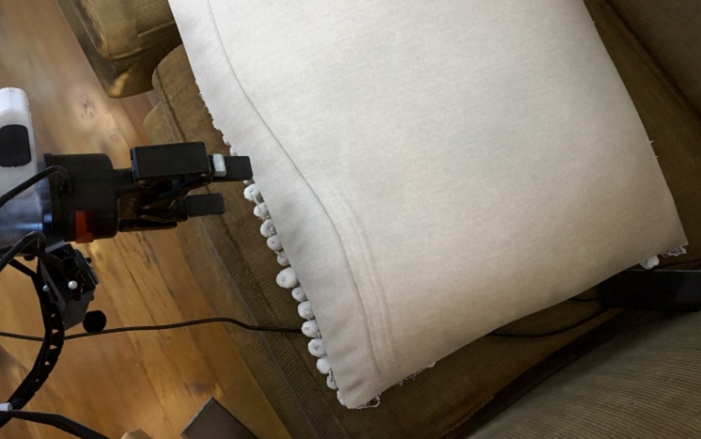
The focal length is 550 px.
Question: Does the gap between the lens and the white pillow located at (530, 180) exceed 110 cm? Write 1 for yes and 0 for no.
Answer: 0

Question: closer to camera: the black cable located at (173, 326) or pixel (159, 189)?
Answer: pixel (159, 189)

Question: am i right that pixel (75, 64) is further from camera than pixel (503, 207)
Write 1 for yes and 0 for no.
Answer: 1

Question: Say the depth of pixel (136, 220). Use cm.
Answer: 52.1

Question: Which one is closer up, pixel (615, 93) or pixel (97, 366)?
Answer: pixel (615, 93)

Question: Roughly how far is the black cable located at (173, 326) from the white pillow located at (530, 180) in the actual scene, in cm?
Answer: 40.9

